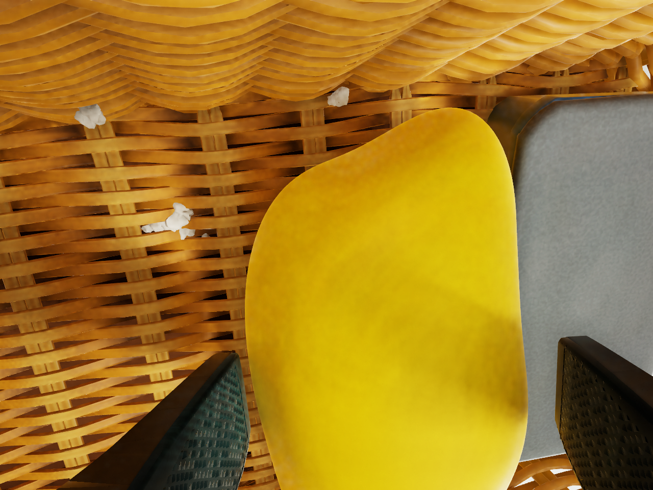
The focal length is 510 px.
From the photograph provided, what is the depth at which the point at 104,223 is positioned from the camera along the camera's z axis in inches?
4.42

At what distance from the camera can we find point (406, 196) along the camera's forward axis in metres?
0.08

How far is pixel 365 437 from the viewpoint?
93 mm

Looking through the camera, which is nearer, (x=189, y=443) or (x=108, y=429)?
(x=189, y=443)

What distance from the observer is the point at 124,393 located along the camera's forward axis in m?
0.13

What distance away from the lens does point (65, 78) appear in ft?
0.24

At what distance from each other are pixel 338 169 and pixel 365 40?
2.5cm

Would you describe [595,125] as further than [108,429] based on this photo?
No

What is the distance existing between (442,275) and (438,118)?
3.1cm

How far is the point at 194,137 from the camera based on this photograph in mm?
115

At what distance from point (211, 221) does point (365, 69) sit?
4.9 centimetres

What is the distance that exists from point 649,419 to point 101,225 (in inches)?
4.31

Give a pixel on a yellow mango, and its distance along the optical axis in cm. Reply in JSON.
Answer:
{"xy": [409, 272], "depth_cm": 8.4}

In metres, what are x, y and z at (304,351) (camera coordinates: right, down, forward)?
(-0.004, 0.019, 0.090)

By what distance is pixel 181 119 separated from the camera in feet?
0.37

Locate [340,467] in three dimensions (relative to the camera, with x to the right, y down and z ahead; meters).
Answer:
(0.003, 0.042, 0.096)

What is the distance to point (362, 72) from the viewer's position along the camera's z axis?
109 millimetres

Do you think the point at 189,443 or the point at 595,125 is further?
the point at 595,125
